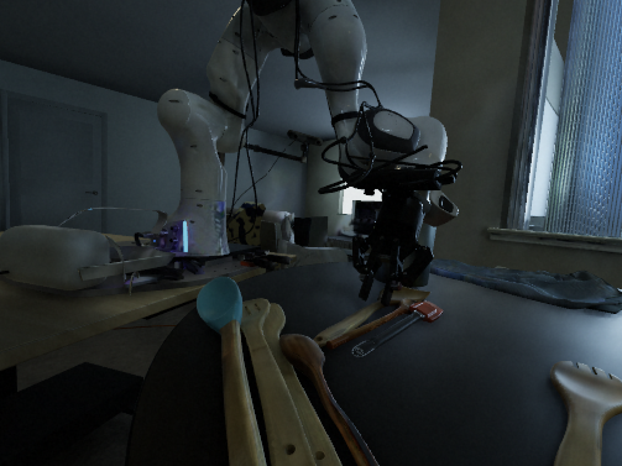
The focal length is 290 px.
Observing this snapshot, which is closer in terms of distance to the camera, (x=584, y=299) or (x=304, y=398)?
(x=304, y=398)

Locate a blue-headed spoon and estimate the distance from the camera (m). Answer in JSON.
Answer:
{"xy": [228, 313], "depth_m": 0.342}

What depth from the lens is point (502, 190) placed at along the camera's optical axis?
3.765 ft

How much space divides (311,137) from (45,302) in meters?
1.080

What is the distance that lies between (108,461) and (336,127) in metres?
1.322

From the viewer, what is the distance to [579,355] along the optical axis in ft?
1.023

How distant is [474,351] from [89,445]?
1.411 m

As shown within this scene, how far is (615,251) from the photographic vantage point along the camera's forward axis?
0.873 metres

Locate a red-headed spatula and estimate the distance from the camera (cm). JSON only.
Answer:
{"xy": [376, 341], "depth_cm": 31.3}

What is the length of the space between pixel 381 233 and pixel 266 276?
0.281 meters

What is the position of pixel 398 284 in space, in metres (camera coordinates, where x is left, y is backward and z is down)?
(-0.133, -0.416, 0.077)

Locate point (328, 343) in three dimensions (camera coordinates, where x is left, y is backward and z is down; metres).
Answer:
(-0.020, -0.307, 0.118)

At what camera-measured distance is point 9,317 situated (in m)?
0.424

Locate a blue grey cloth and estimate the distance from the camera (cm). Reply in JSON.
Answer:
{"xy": [600, 296], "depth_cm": 51.1}

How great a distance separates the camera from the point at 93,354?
1751 mm

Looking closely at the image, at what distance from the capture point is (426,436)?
0.189m

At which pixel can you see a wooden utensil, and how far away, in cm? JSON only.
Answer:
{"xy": [333, 333], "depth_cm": 32.6}

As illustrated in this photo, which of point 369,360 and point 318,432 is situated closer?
point 318,432

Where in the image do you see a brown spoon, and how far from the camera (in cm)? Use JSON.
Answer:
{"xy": [303, 357], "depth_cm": 25.6}

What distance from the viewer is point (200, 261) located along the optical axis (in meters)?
0.718

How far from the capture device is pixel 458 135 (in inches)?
51.05

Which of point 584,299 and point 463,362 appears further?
point 584,299
